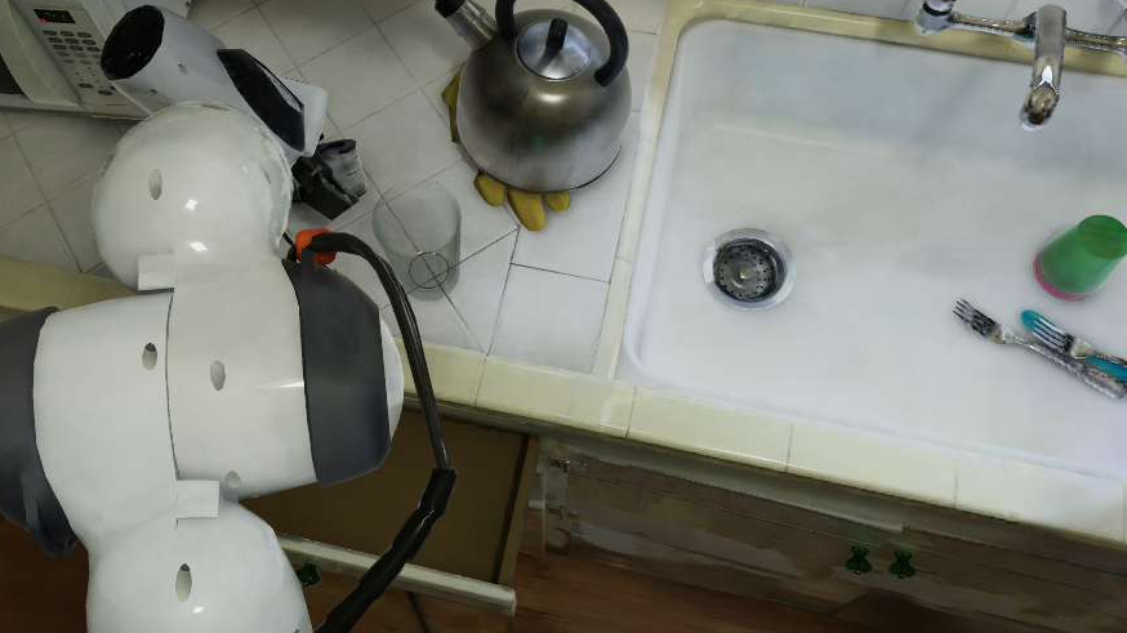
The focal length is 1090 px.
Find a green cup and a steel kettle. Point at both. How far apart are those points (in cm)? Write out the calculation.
Green cup: at (1100, 241), depth: about 122.6 cm
Steel kettle: at (542, 132), depth: about 111.4 cm
Gap across the image: about 64.4 cm
Depth gap = 122.6 - 111.4 = 11.2 cm
Straight-line distance = sqrt(gap across the image^2 + depth gap^2) = sqrt(64.4^2 + 11.2^2) = 65.4 cm
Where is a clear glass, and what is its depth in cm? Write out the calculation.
Location: (431, 272)
Edge pixels: (376, 239), (460, 239)
Span in pixels = 460 - 376 = 84 px
Actual span: about 8.1 cm
Depth = focal length * actual span / span in pixels = 1090 * 8.1 / 84 = 105.1 cm
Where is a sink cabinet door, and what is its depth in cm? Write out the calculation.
Location: (653, 517)
Edge pixels: (567, 488), (868, 554)
Span in pixels = sqrt((868 - 567)^2 + (554 - 488)^2) = 308 px
Actual span: about 36.6 cm
Depth = focal length * actual span / span in pixels = 1090 * 36.6 / 308 = 129.5 cm
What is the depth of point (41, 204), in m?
1.251
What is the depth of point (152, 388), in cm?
50.8
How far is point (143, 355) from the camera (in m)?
0.516
